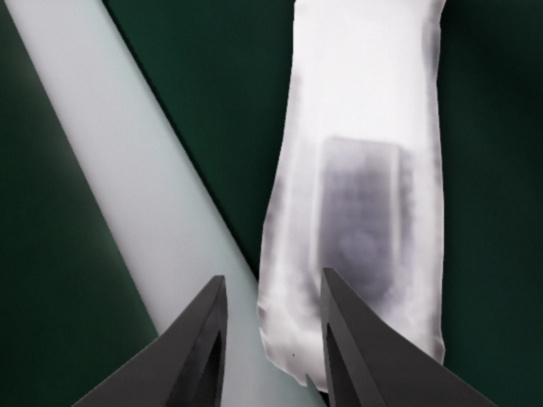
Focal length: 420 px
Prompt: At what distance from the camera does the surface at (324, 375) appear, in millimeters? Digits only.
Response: 155

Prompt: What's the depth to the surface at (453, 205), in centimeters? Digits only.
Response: 19

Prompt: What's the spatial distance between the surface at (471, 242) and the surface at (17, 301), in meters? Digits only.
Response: 0.19

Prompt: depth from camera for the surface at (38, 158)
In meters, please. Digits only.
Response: 0.19

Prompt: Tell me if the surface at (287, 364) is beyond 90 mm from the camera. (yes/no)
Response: yes

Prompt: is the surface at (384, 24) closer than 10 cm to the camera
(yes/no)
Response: no

